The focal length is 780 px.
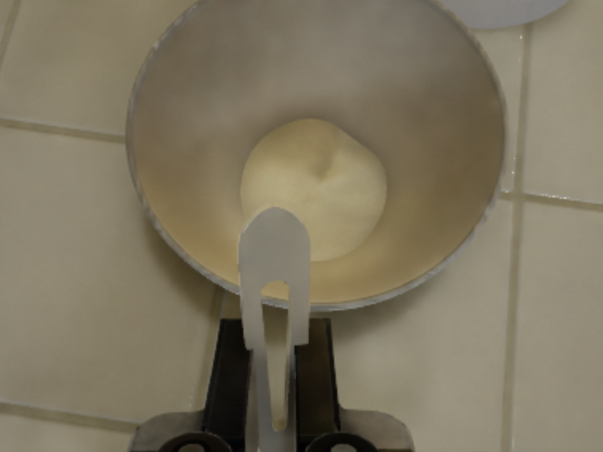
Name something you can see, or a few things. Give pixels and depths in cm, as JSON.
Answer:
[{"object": "white plastic spoon", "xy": [268, 247], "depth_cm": 13.5}]

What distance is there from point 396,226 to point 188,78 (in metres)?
0.095

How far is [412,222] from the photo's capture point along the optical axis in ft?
0.944

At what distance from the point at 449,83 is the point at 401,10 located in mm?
32

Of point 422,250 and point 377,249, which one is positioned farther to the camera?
point 377,249

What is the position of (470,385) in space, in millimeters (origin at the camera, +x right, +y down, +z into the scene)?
(63, 59, 289)

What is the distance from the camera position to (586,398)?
11.33 inches

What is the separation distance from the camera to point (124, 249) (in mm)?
303

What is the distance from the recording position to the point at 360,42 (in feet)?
0.973

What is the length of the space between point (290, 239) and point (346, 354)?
16.4cm

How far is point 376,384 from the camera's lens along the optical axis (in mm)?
288

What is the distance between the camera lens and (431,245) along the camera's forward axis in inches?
10.51

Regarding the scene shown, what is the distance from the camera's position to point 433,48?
0.283 m

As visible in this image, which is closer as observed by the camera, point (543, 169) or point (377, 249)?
point (377, 249)

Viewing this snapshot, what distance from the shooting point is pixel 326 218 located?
0.301 metres

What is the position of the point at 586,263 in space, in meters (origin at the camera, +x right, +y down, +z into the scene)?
(0.112, 0.015, 0.305)

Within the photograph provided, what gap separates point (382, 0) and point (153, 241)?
0.126 m

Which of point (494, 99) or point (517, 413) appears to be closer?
point (494, 99)
